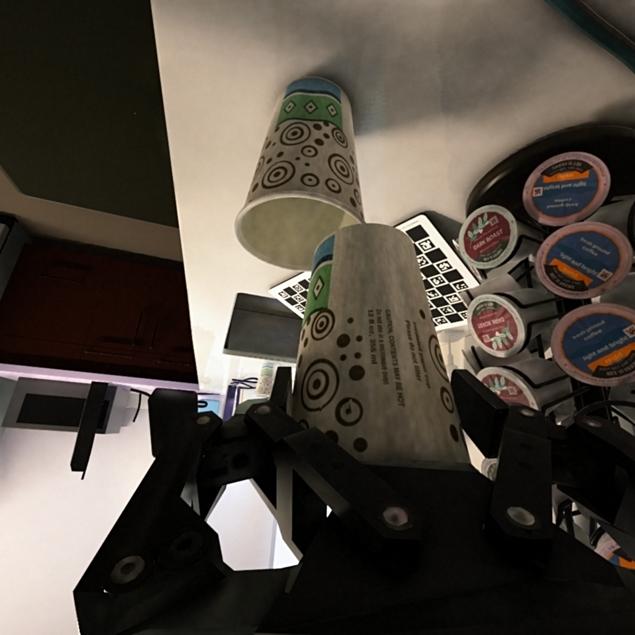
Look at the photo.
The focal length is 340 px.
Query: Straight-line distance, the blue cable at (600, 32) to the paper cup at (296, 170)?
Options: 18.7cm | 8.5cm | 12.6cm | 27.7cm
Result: 18.7cm
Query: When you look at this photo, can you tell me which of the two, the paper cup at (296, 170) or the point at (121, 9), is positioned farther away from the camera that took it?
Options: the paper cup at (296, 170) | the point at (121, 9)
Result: the point at (121, 9)
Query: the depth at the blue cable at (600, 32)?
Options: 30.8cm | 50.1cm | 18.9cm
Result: 18.9cm
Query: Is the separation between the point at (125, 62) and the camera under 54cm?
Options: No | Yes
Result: No
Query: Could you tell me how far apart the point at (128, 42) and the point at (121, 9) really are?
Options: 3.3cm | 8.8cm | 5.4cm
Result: 8.8cm
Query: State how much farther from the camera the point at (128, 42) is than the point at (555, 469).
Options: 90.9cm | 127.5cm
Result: 90.9cm
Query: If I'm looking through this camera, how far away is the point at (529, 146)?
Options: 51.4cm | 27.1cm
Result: 27.1cm
